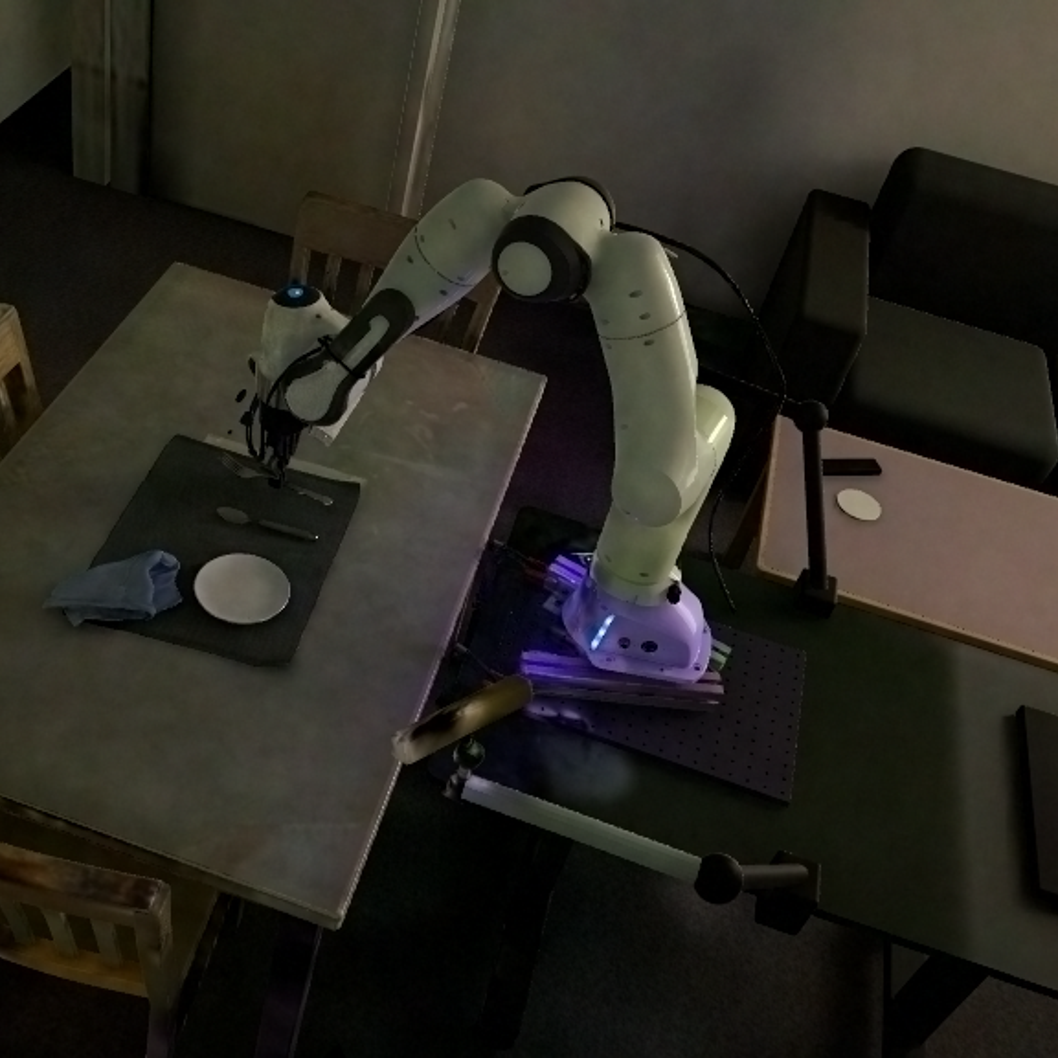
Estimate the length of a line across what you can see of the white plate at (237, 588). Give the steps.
Actual size ≈ 14.0 cm
Edge pixels: (194, 588), (289, 588)
Apparent size = 289 − 194 = 95 px
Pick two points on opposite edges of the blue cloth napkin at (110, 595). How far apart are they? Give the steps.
Actual size ≈ 16.3 cm
Edge pixels: (64, 609), (174, 577)
Apparent size = √((174 − 64)² + (609 − 577)²) = 115 px
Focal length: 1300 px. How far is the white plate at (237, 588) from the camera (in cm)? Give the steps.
Distance from the camera = focal length × actual size / apparent size = 1300 × 14.0 / 95 = 191.6 cm
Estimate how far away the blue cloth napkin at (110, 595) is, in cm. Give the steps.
Distance from the camera = focal length × actual size / apparent size = 1300 × 16.3 / 115 = 184.3 cm
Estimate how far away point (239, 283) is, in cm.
250.9
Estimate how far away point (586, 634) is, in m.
1.87
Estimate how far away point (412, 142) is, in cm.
373.8
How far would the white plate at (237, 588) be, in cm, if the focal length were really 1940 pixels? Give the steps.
Distance from the camera = focal length × actual size / apparent size = 1940 × 14.0 / 95 = 285.9 cm
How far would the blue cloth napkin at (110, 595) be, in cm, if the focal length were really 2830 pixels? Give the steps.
Distance from the camera = focal length × actual size / apparent size = 2830 × 16.3 / 115 = 401.1 cm
